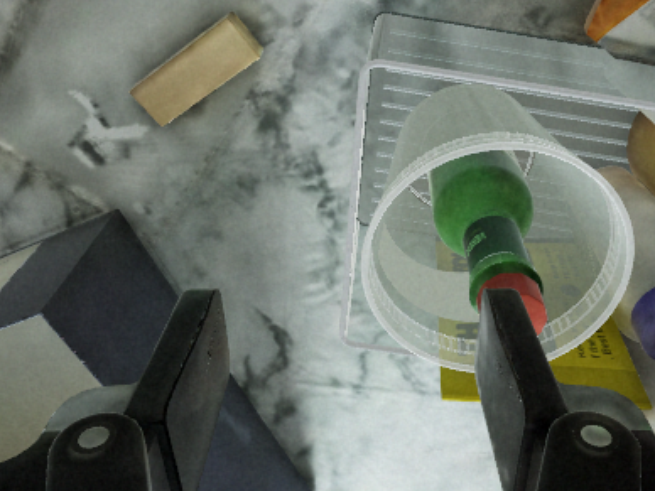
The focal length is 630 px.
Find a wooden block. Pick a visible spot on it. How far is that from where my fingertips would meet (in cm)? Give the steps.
Where the fingertips would meet: pixel (351, 316), depth ≈ 13.2 cm
Wooden block: pixel (218, 46), depth ≈ 34.8 cm
Ahead = object depth − fingertip depth = 34.8 − 13.2 = 21.6 cm
Right of the fingertips ≈ -7.6 cm
Down from the fingertips ≈ -12.8 cm
Distance = √(ahead² + right² + down²) = √(21.6² + (-7.6)² + (-12.8)²) = 26.2 cm
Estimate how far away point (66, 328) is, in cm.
33.7
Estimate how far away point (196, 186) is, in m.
0.411
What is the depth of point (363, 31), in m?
0.357
